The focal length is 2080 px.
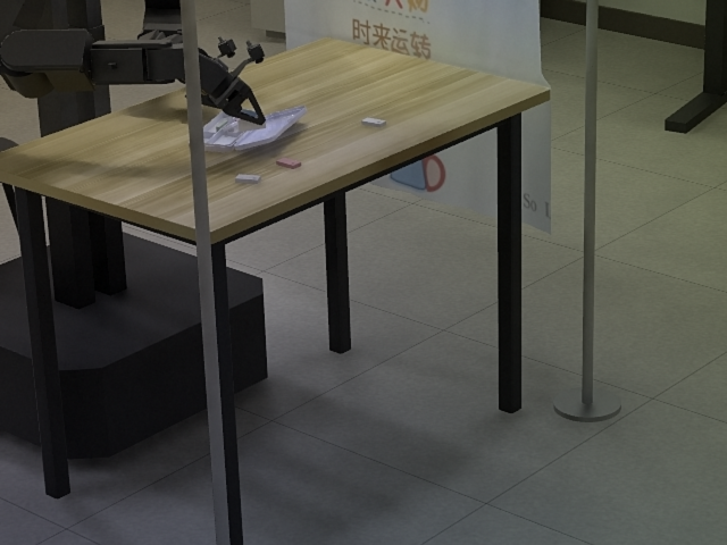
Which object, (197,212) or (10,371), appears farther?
(10,371)

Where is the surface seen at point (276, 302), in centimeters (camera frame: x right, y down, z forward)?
(-21.7, 7.5, 518.4)

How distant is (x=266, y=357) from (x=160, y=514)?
23.36 inches

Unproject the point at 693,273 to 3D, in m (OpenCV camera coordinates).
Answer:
(0.837, 0.001, 5.274)

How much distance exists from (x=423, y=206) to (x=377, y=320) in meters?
0.771

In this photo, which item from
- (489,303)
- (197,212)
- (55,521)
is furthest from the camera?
(489,303)

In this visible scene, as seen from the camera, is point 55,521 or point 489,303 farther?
point 489,303

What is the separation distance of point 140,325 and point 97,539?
0.553 metres

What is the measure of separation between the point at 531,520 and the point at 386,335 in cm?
94.1

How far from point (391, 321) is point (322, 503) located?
898 mm

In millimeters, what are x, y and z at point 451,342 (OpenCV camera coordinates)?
(209, 166, 4938)

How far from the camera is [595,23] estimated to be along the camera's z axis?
167.38 inches

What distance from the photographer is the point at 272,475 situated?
436.1 centimetres

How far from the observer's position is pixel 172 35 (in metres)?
4.202

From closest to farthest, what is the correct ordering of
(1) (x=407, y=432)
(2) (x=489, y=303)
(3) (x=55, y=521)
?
(3) (x=55, y=521) < (1) (x=407, y=432) < (2) (x=489, y=303)

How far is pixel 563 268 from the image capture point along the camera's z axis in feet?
17.476

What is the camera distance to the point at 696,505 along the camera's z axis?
4.188m

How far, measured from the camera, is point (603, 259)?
5.373 metres

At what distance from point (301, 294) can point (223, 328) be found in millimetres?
1438

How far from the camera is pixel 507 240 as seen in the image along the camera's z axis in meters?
4.430

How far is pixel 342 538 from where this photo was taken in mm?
4111

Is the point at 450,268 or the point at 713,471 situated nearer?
the point at 713,471

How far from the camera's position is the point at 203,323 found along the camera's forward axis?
11.751 feet
